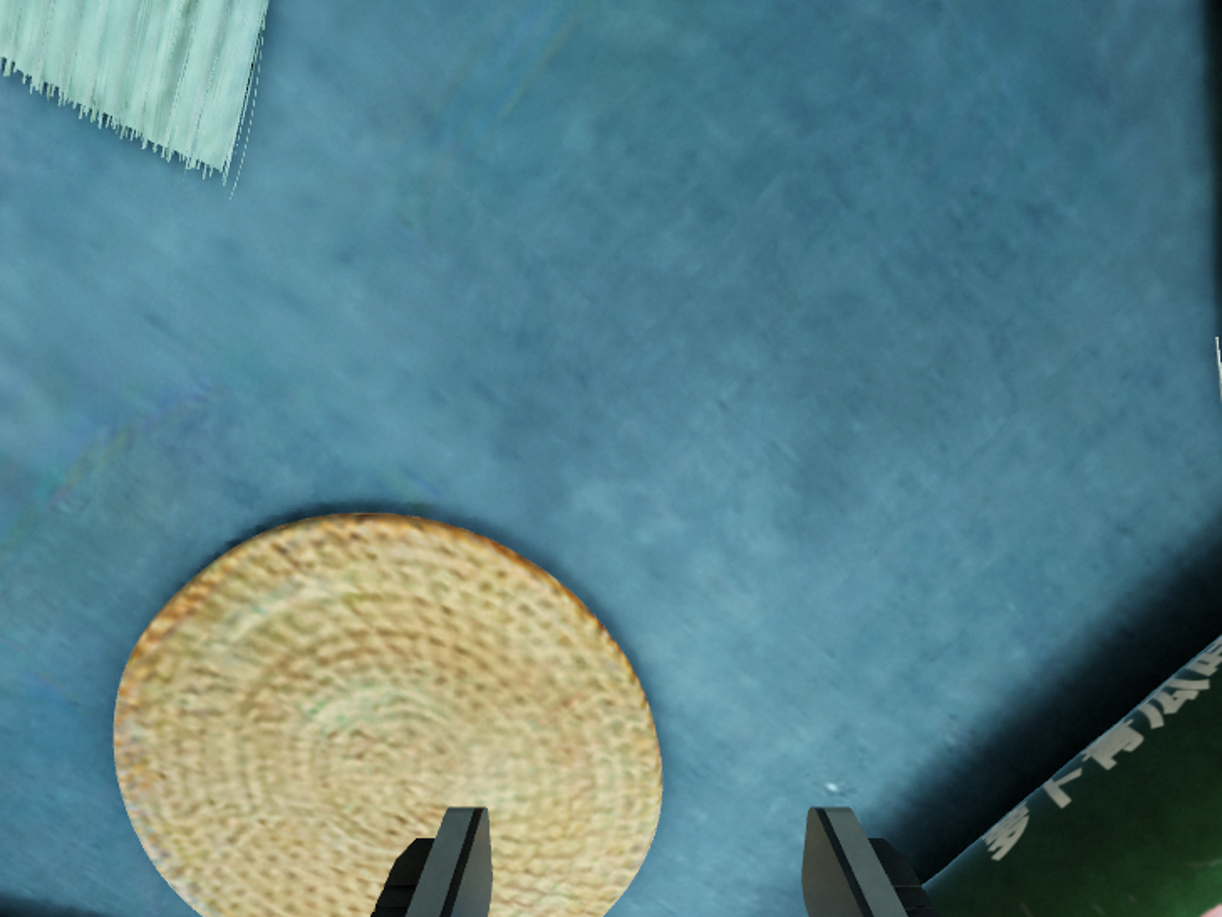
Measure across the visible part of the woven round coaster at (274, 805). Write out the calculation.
Actual size ≈ 15.7 cm
Edge pixels: (114, 742), (660, 755)
Size in the image = √((660 - 114)² + (755 - 742)²) = 546 px
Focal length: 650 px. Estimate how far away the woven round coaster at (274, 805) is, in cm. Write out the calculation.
Distance from the camera = focal length × actual size / size in the image = 650 × 15.7 / 546 = 18.7 cm
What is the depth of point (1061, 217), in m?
0.154
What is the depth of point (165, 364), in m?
0.165
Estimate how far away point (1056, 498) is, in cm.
17.2
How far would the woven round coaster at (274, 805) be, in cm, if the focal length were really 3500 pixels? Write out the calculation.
Distance from the camera = focal length × actual size / size in the image = 3500 × 15.7 / 546 = 100.6 cm
